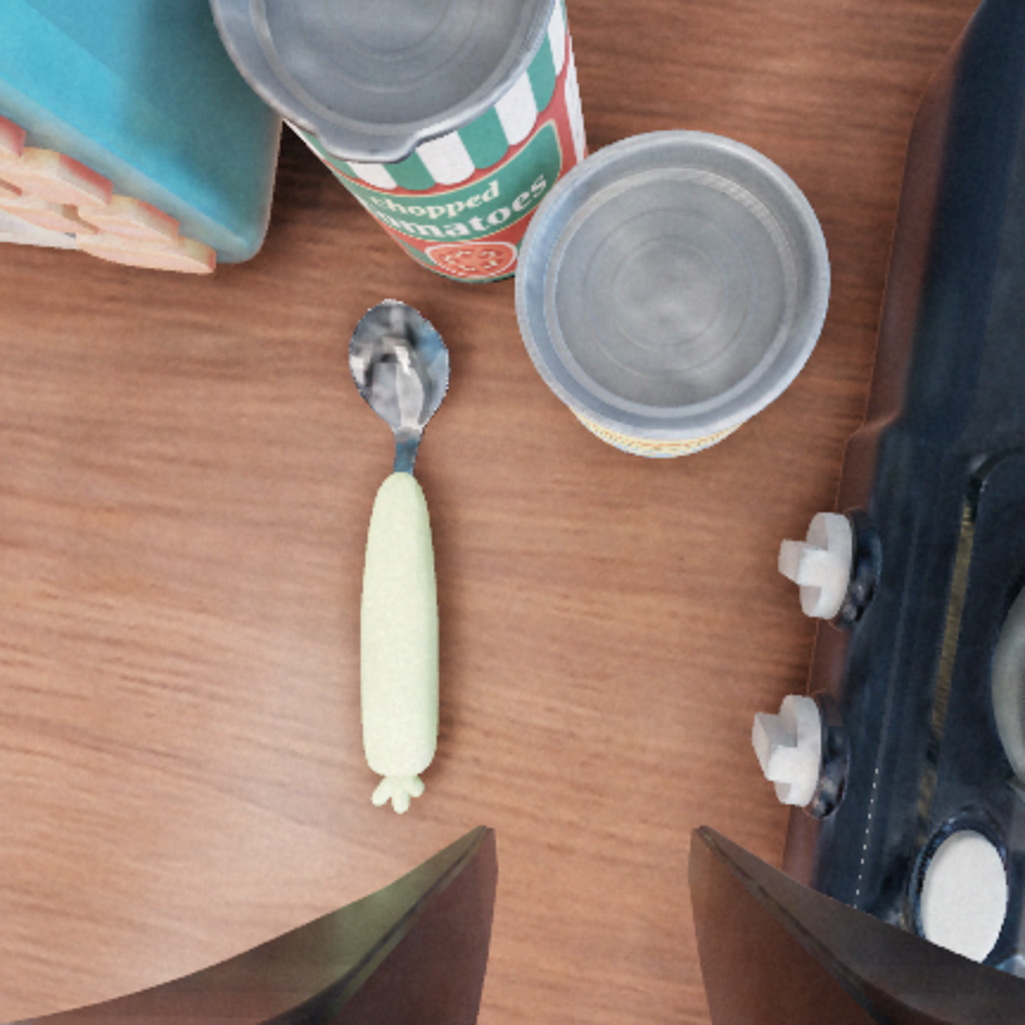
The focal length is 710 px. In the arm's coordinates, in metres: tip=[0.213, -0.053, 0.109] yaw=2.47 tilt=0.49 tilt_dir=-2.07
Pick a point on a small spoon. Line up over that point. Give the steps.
Small spoon: pixel (406, 694)
Where the gripper would land: (617, 691)
Gap right in the image ≈ -0.059 m
Gap up in the image ≈ 0.002 m
Image right, in the arm's axes = (cos(yaw), sin(yaw)) = (cos(2.47), sin(2.47)) = (-0.783, 0.622)
Image up, in the arm's axes = (-sin(yaw), cos(yaw)) = (-0.622, -0.783)
Move = gap right × image right + gap up × image up = -0.059 × (-0.783, 0.622) + 0.002 × (-0.622, -0.783) = (0.045, -0.038) m
New position = tip + move = (0.213, -0.053) + (0.045, -0.038) = (0.258, -0.091) m
Length of the move = √(0.045² + (-0.038)²) = 0.059 m
Lined up before the move (within 0.02 m)? 0.059 ≥ 0.02, so no
